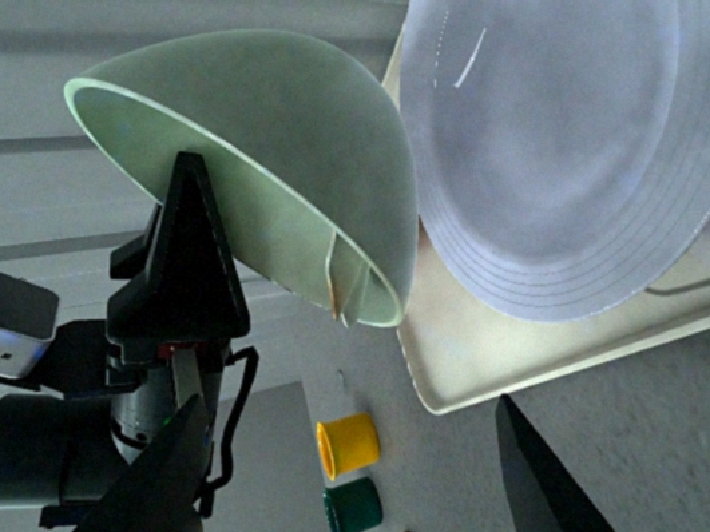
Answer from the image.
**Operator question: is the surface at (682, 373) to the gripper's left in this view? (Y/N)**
N

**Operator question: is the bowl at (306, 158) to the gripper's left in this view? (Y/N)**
Y

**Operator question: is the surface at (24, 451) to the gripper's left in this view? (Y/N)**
Y

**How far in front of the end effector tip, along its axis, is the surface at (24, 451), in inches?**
1.9 inches forward.

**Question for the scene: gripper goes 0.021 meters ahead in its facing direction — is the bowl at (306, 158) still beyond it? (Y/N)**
Y

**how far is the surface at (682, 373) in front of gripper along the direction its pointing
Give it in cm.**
About 5.3 centimeters, forward only.

